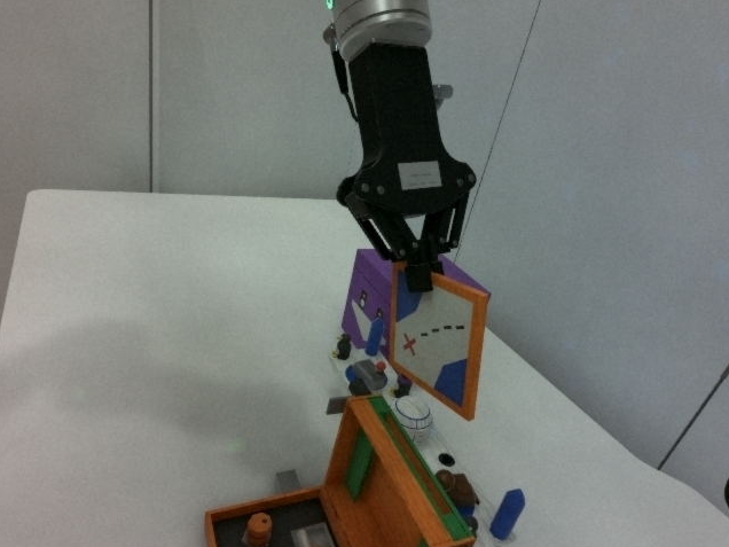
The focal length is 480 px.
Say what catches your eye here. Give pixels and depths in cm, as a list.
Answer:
- seal [373, 373]: 44.1 cm
- map [428, 333]: 30.0 cm

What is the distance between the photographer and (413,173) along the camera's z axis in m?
0.283

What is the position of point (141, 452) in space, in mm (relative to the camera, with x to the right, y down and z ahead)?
(-181, 146, 386)

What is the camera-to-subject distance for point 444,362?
292mm

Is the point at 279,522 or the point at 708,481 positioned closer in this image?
the point at 279,522

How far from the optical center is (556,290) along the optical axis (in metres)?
0.623

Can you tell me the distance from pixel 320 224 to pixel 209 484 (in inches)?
24.17

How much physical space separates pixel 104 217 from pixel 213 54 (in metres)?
0.342

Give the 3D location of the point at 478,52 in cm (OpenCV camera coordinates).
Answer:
(17.1, -33.0, 73.8)

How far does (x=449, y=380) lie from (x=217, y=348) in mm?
319

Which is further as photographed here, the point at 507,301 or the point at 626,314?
the point at 507,301

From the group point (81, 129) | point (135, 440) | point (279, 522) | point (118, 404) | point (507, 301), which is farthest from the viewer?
point (81, 129)

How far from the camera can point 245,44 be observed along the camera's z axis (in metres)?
0.881

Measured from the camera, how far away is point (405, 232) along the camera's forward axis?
0.281 m

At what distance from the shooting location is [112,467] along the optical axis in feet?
1.210

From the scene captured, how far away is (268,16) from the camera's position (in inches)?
34.63

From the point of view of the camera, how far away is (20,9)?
0.750m

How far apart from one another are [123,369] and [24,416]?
0.089 meters
